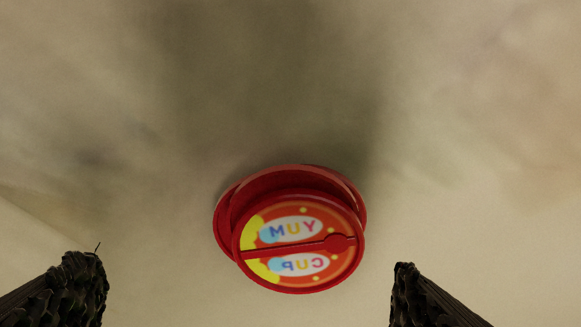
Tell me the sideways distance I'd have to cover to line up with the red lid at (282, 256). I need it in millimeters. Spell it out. eleven millimetres right
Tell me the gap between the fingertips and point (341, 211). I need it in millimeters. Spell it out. fifty-seven millimetres
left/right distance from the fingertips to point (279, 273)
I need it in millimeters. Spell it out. nine millimetres right
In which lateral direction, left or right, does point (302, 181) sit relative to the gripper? right
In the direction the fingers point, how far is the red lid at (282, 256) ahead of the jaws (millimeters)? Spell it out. forty-nine millimetres
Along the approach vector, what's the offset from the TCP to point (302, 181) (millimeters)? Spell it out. fifty-three millimetres
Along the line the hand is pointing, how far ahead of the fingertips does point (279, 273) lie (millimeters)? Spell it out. fifty millimetres
